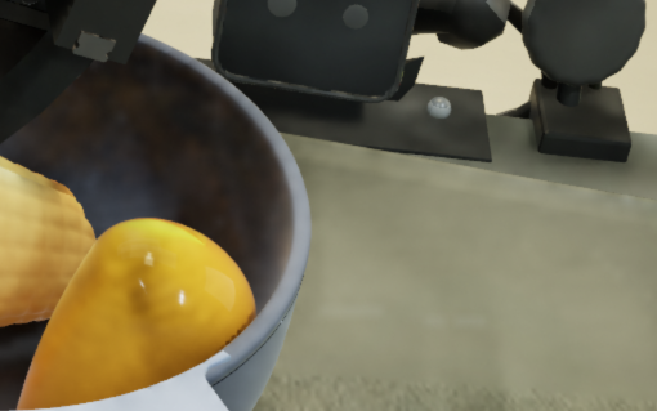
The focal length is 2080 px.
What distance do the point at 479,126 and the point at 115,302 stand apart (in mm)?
168

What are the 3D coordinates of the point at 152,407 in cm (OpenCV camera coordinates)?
(-2.9, 3.3, 33.8)

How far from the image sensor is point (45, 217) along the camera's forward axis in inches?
15.85

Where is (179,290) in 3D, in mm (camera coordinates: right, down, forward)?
(-26, 15, 357)

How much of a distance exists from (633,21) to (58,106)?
0.490ft

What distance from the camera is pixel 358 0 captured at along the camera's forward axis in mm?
479

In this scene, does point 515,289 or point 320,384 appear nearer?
point 320,384

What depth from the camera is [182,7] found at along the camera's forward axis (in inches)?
74.35

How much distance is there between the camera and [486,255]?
1.530 ft

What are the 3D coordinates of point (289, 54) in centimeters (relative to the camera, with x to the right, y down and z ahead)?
(-0.9, -3.5, 48.4)

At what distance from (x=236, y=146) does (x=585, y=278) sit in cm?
9.8

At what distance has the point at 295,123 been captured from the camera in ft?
1.621

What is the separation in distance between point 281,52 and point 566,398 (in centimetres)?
10.9

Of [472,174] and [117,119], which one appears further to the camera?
[472,174]

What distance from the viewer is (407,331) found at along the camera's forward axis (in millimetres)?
442

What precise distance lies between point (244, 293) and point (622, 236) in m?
0.139

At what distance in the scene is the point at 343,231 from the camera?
465mm

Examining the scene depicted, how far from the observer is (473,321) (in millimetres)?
448

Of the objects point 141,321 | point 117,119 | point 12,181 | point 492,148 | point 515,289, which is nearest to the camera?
point 141,321

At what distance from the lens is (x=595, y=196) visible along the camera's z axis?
48.8 cm

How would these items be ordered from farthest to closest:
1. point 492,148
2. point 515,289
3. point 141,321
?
1. point 492,148
2. point 515,289
3. point 141,321

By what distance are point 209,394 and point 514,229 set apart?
14.9cm

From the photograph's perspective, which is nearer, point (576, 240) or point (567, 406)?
point (567, 406)
